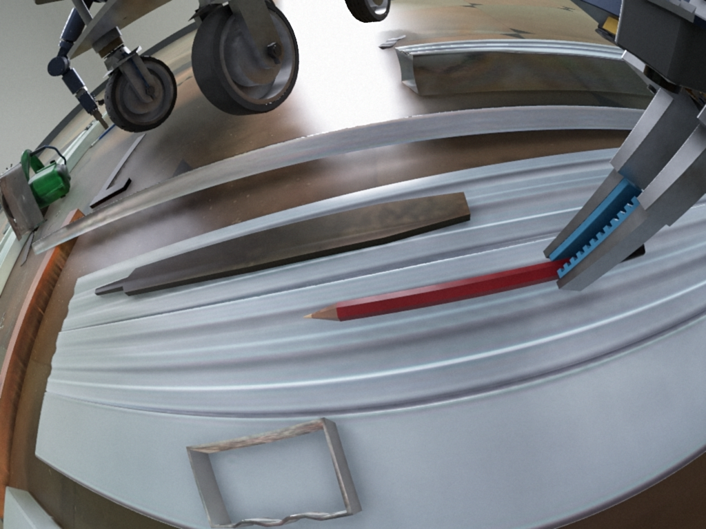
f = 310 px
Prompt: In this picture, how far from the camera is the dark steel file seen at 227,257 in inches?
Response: ~7.9 in

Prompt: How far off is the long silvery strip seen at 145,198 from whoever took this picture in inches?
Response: ~12.6 in

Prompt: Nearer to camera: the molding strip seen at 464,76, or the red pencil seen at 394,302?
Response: the red pencil

